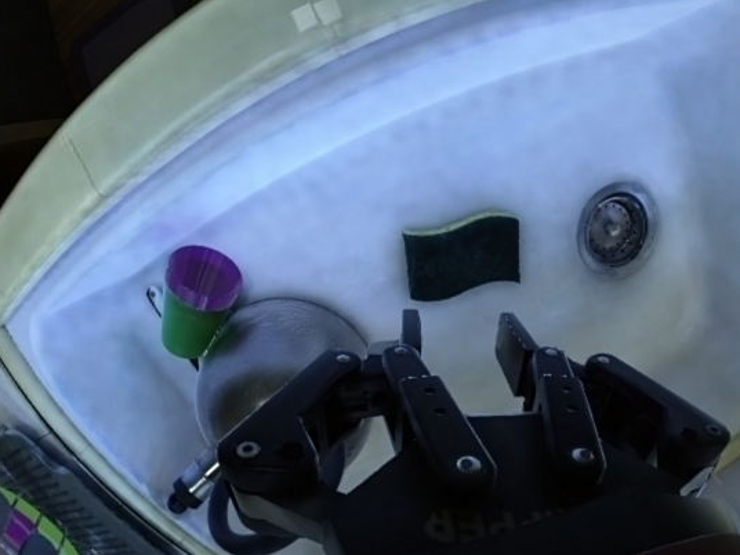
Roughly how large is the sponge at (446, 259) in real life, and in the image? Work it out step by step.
True size ≈ 11.1 cm
Edge pixels: (407, 268), (518, 244)
Apparent size = √((518 - 407)² + (268 - 244)²) = 114 px
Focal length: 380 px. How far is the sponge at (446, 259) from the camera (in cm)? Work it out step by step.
Depth = focal length · true size / apparent size = 380 · 11.1 / 114 = 37.0 cm
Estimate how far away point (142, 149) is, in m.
0.151
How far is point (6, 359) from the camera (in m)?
0.198
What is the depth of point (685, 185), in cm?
37.4
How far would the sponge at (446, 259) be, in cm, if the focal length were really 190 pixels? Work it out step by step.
Depth = focal length · true size / apparent size = 190 · 11.1 / 114 = 18.5 cm
